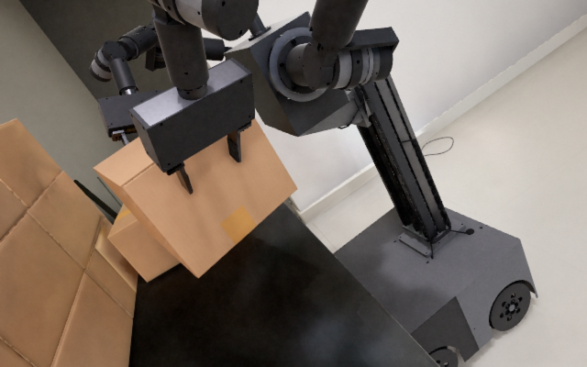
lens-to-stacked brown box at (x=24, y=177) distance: 0.987 metres
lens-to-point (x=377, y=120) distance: 1.154 metres
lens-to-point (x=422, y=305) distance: 1.203 metres
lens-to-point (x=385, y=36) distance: 0.692 metres
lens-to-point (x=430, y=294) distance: 1.224 metres
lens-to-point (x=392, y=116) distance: 1.202 metres
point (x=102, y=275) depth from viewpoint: 1.043 metres
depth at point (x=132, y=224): 1.122 metres
